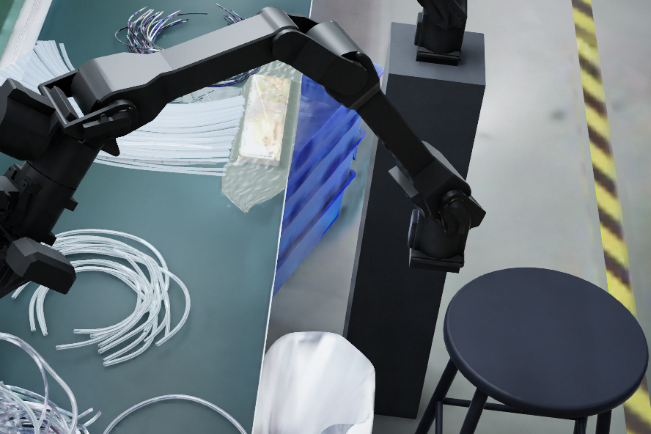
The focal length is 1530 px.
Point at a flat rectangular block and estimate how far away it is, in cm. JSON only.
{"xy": [248, 161], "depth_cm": 197.6}
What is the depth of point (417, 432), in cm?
254.8
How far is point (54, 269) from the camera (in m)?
1.449
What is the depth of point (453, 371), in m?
2.416
